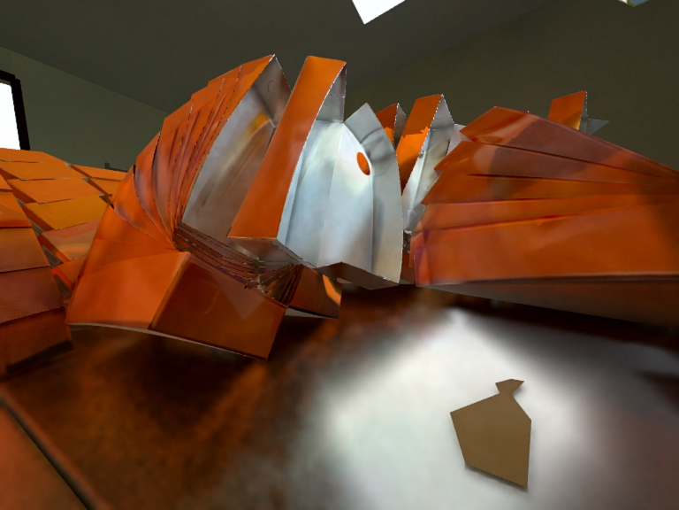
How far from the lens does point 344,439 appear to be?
11.3cm

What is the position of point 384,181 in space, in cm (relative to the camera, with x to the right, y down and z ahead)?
(7.4, -12.1, 39.4)

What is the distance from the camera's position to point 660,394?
120 mm

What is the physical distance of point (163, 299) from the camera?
14.2cm

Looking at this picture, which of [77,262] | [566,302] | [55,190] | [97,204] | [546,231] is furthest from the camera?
[97,204]

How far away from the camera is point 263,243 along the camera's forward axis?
0.19 metres

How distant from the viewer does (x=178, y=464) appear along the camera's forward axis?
108mm

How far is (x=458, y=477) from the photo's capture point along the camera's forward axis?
8.9 centimetres

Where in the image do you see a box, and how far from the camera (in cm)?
(308, 197), 31.2 cm

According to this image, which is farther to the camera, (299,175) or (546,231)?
(299,175)

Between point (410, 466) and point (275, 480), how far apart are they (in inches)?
2.17

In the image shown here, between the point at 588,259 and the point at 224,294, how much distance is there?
26.6 centimetres

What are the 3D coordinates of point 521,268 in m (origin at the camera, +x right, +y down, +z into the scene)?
(0.160, 0.012, 0.208)

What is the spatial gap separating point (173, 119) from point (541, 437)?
17.02 inches

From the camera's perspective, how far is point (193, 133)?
0.25m

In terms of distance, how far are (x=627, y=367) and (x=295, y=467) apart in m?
0.20

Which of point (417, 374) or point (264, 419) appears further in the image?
point (417, 374)

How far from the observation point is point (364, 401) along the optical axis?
0.14 m
